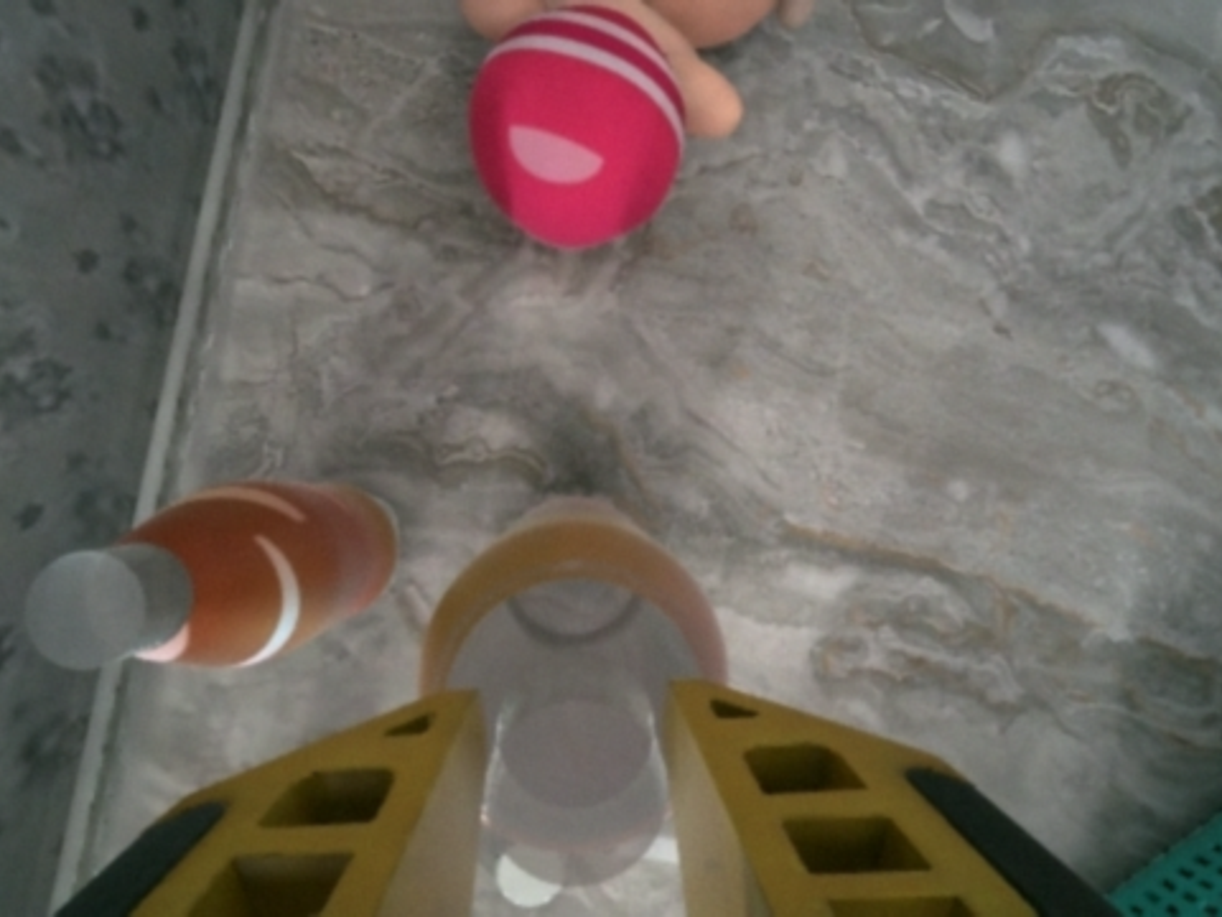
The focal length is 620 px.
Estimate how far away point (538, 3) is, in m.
0.247
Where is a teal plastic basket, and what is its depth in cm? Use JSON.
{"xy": [1213, 829], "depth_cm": 28.5}
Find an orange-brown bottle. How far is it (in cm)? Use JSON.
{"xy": [225, 610], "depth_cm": 15.6}
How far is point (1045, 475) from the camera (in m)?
0.303
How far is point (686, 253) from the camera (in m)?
0.302
